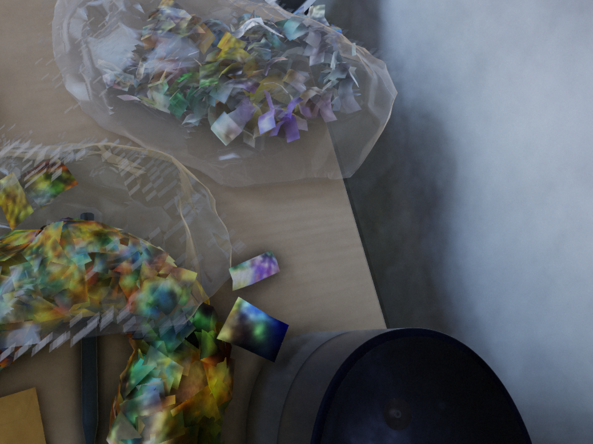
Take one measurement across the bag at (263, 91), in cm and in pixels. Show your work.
True span ≈ 23.5 cm
Edge pixels: (52, 30), (384, 127)
Apparent span = √((384 − 52)² + (127 − 30)²) = 346 px
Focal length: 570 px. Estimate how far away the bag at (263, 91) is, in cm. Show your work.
Depth = focal length × true span / apparent span = 570 × 23.5 / 346 = 38.7 cm
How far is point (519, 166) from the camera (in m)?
0.375
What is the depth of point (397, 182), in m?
0.541
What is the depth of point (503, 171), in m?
0.391
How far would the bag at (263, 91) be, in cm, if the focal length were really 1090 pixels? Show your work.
Depth = focal length × true span / apparent span = 1090 × 23.5 / 346 = 74.0 cm
